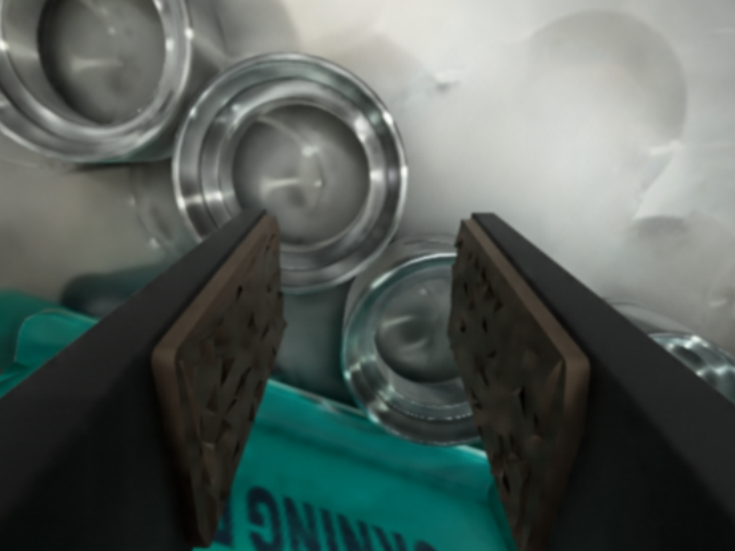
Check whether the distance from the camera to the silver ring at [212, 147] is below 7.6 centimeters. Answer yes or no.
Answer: no
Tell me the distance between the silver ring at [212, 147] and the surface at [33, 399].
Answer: 12.6 centimeters
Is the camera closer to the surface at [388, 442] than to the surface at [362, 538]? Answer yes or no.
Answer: no
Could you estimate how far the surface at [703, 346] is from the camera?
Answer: 15.6 centimeters
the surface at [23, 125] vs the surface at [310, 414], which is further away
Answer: the surface at [310, 414]
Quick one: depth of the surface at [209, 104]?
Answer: 13.3 centimeters
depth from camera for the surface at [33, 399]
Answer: 2.9 centimeters
